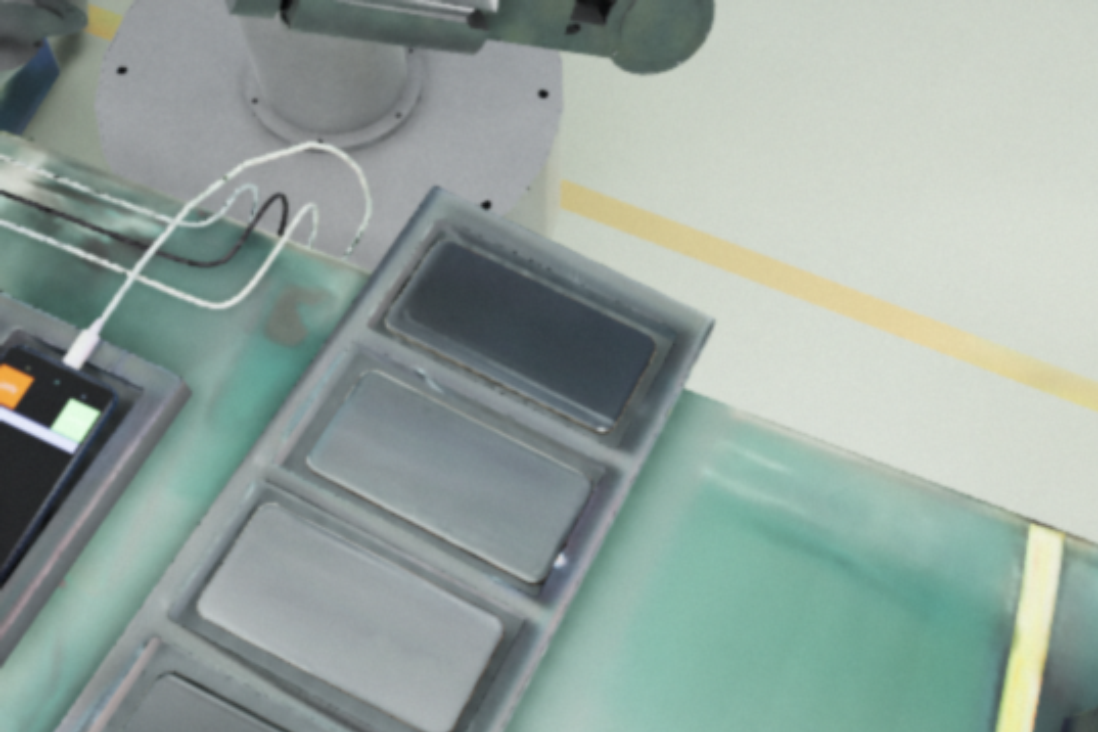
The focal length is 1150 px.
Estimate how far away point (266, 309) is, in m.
0.727
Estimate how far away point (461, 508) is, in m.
0.672
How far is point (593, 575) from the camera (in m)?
0.677
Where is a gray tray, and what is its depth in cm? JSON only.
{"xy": [285, 479], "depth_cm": 66.2}
